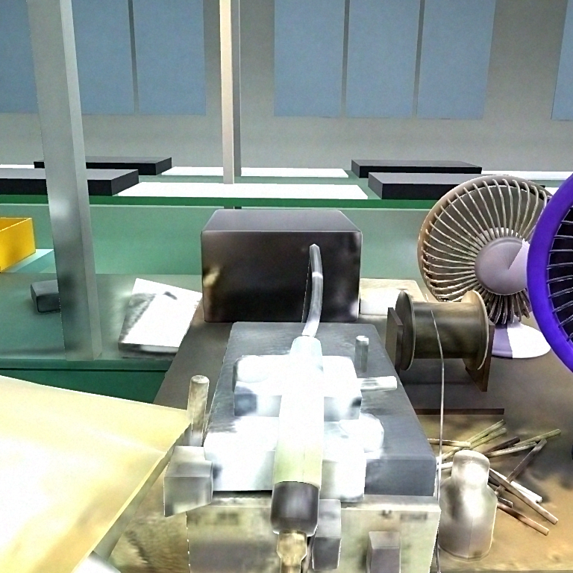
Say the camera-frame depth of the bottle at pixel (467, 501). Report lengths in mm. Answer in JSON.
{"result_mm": 273}
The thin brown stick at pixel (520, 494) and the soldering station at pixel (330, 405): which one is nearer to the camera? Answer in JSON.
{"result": "soldering station"}
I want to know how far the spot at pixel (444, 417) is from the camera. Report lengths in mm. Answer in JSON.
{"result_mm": 412}
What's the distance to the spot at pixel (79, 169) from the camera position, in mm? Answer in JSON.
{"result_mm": 634}
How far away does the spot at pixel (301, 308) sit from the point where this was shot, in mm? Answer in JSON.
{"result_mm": 587}
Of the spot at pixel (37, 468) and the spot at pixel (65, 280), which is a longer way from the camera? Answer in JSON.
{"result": "spot at pixel (65, 280)"}
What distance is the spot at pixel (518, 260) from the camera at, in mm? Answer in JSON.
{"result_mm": 485}
